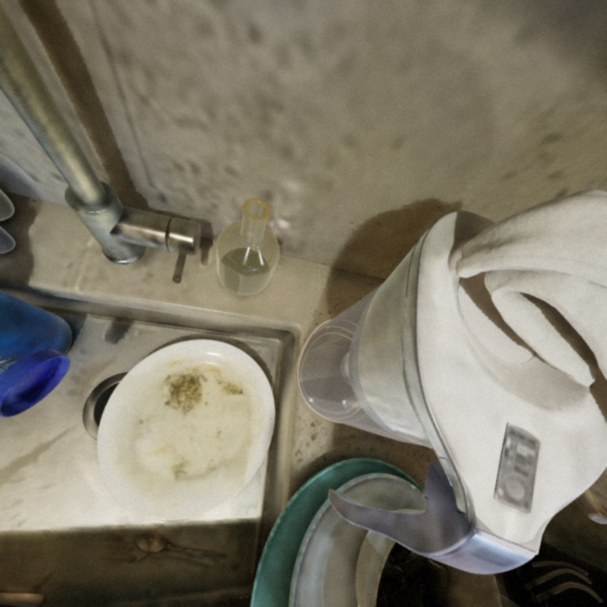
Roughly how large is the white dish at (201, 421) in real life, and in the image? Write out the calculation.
Physical span ≈ 27.0 cm
Edge pixels: (128, 372), (243, 486)
Span in the image = √((243 − 128)² + (486 − 372)²) = 162 px
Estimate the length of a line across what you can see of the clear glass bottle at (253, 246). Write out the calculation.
Physical span ≈ 7.8 cm
Edge pixels: (216, 246), (278, 246)
Span in the image = 278 − 216 = 62 px
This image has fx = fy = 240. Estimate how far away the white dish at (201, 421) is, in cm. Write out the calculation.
Distance from the camera = focal length × physical span ÷ span in the image = 240 × 27.0 ÷ 162 = 40.0 cm
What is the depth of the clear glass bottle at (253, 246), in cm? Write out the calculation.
Distance from the camera = focal length × physical span ÷ span in the image = 240 × 7.8 ÷ 62 = 30.2 cm
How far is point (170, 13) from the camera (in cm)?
16.1
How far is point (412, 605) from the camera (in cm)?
27.4
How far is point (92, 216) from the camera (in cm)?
25.0
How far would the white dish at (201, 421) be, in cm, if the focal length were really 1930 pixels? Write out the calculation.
Distance from the camera = focal length × physical span ÷ span in the image = 1930 × 27.0 ÷ 162 = 321.7 cm
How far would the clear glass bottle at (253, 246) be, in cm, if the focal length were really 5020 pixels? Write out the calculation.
Distance from the camera = focal length × physical span ÷ span in the image = 5020 × 7.8 ÷ 62 = 631.5 cm
